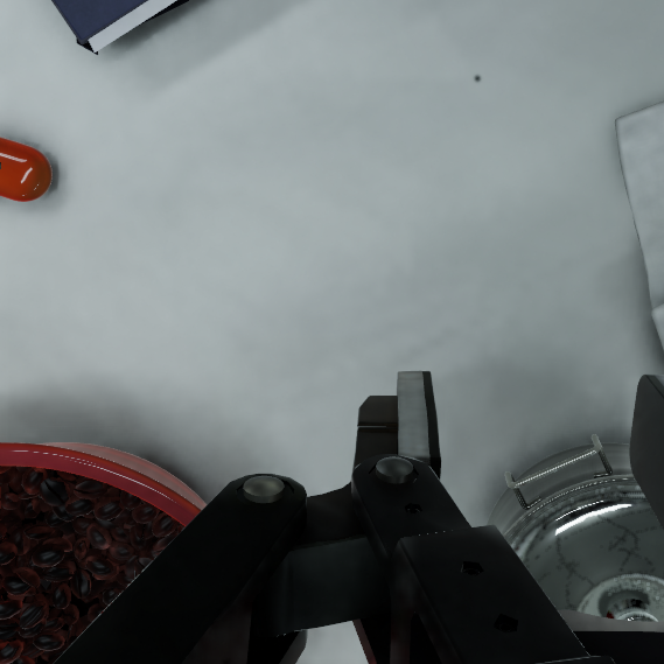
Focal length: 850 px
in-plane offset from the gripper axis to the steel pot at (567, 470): 3.5 centimeters right, 7.3 centimeters down
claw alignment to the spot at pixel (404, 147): 2.1 centimeters left, 3.4 centimeters up
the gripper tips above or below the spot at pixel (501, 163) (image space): below
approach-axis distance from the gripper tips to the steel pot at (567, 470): 10.6 centimeters
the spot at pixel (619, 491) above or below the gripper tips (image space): below
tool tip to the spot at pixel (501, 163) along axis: 12.8 centimeters
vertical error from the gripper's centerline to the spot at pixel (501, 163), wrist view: 2.9 centimeters up
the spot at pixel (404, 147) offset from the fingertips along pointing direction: 12.8 centimeters
